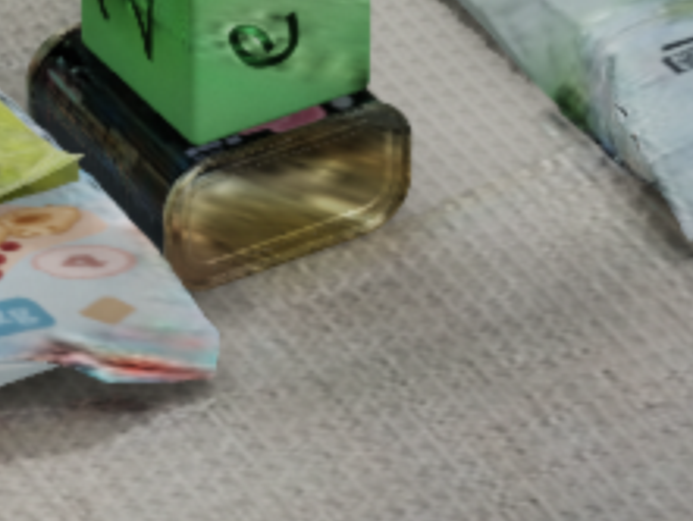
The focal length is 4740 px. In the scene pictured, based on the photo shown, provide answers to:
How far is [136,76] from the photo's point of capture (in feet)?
4.911

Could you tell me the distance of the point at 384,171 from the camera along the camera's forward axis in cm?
151.8

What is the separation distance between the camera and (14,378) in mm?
1456

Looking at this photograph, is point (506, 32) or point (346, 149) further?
point (506, 32)

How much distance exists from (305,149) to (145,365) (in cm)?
9.8

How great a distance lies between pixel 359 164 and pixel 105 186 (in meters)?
0.081

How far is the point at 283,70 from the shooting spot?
4.857ft

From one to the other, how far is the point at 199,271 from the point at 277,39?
80mm

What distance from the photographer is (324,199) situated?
1511mm

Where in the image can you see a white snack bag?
(641, 67)

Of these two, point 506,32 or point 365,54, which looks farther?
point 506,32

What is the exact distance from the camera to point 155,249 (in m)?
1.471

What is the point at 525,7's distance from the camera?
160.1cm

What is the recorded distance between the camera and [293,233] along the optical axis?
1510mm

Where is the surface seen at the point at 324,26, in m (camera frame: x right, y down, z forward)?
(-0.007, -0.073, 1.481)

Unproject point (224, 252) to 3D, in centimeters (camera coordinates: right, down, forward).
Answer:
(-3.9, -0.2, 149.9)

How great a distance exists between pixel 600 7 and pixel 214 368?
8.55 inches
